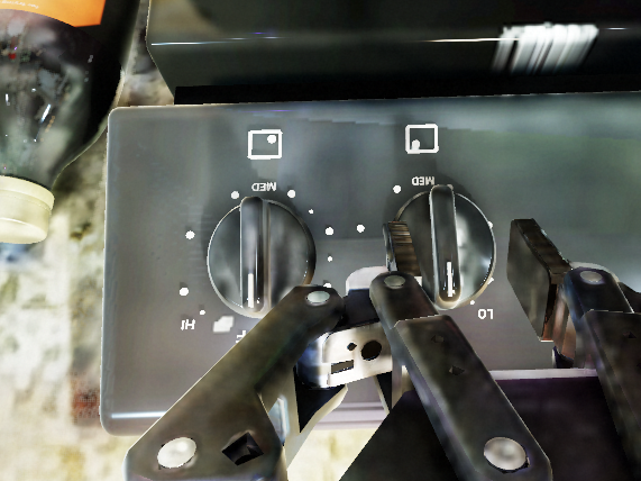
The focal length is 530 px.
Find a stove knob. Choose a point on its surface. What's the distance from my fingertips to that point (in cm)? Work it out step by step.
Where the fingertips would meet: pixel (458, 247), depth ≈ 17.2 cm
Stove knob: pixel (267, 226), depth ≈ 21.5 cm
Forward = object depth - fingertip depth = 21.5 - 17.2 = 4.3 cm
Right of the fingertips ≈ -7.0 cm
Down from the fingertips ≈ -0.6 cm
Total distance = √(forward² + right² + down²) = √(4.3² + (-7.0)² + (-0.6)²) = 8.2 cm
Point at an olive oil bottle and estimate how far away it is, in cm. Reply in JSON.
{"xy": [14, 59], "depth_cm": 23.7}
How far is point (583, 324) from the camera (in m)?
0.11
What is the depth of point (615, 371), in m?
0.09
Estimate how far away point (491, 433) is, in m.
0.08
